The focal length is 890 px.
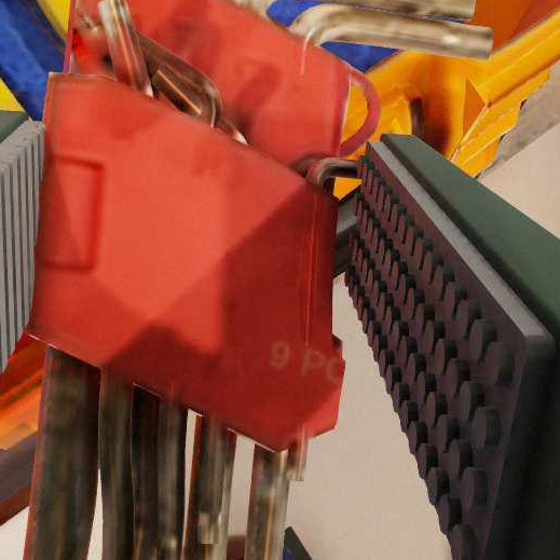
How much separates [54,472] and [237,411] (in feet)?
0.085

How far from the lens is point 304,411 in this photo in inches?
4.65

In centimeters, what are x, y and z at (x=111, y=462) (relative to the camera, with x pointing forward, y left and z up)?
(11.0, 2.1, -2.3)

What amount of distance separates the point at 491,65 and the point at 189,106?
10.2cm

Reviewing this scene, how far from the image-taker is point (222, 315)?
117mm

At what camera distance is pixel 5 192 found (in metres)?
0.093

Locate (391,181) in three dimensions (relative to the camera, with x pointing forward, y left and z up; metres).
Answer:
(0.105, -0.013, 0.011)

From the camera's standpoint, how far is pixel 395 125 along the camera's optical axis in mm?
210

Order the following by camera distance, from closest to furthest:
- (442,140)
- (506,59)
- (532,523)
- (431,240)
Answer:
(532,523)
(431,240)
(506,59)
(442,140)

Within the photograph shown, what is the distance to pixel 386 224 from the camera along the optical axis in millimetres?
106

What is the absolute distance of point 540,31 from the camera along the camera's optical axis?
20.4cm

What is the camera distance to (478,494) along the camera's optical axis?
6.5 cm

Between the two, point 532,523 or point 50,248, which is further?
point 50,248

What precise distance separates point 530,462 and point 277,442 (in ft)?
0.190

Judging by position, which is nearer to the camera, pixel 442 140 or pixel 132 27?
pixel 132 27

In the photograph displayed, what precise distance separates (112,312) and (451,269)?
0.166ft

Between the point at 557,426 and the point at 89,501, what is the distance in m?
0.075

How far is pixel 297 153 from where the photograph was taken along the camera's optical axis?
0.426 ft

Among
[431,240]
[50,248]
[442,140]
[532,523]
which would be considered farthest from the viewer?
[442,140]

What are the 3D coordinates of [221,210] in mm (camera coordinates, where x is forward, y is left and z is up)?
(119, 8, 9)

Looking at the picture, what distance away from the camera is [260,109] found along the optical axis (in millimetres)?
129

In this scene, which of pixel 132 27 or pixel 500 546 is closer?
pixel 500 546
